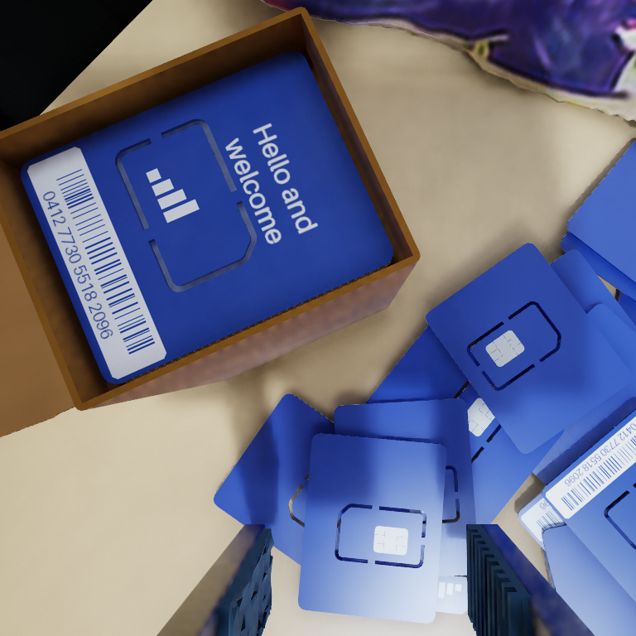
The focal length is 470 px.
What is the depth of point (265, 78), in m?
0.087
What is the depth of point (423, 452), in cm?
15.2
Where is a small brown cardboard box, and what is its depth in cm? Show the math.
Pixel: (108, 233)
Edge pixels: (73, 101), (193, 387)
Size in the image = sqrt((193 - 73)^2 + (387 - 101)^2) = 310 px
Real size ≈ 5.7 cm
Distance from the camera = focal length * real size / size in the image = 470 * 5.7 / 310 = 8.6 cm
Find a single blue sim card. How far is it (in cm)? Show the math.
Pixel: (352, 458)
Edge pixels: (365, 616), (381, 438)
Size in the image = sqrt((381 - 365)^2 + (616 - 438)^2) = 179 px
Real size ≈ 5.6 cm
Distance from the camera = focal length * real size / size in the image = 470 * 5.6 / 179 = 14.7 cm
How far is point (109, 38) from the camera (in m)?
0.199
